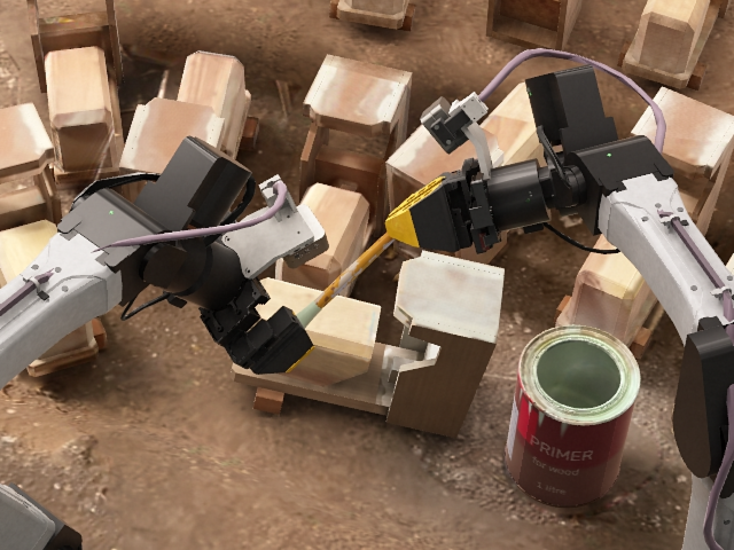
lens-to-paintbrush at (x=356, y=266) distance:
1.9 m
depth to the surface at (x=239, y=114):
2.4 m
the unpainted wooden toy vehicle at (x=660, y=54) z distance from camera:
2.5 m
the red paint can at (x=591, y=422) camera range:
2.0 m
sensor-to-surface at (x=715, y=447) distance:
1.7 m
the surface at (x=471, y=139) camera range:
1.9 m
